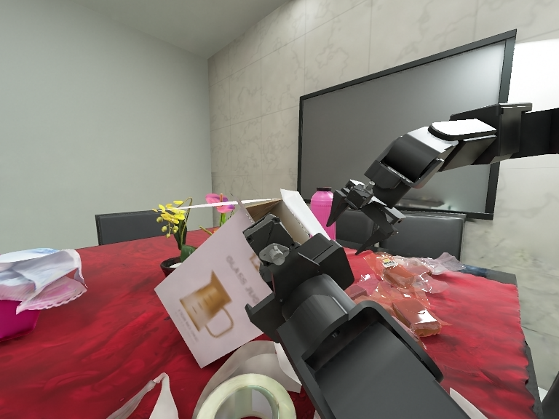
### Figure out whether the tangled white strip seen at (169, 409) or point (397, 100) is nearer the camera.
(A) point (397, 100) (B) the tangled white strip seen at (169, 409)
(B)

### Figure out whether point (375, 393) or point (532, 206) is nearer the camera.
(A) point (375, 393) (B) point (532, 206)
(A)

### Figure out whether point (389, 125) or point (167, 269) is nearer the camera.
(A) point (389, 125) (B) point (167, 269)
(B)

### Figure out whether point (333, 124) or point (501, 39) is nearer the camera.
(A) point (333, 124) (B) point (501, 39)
(B)

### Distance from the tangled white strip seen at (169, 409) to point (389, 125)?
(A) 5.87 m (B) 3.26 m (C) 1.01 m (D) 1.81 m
(D)

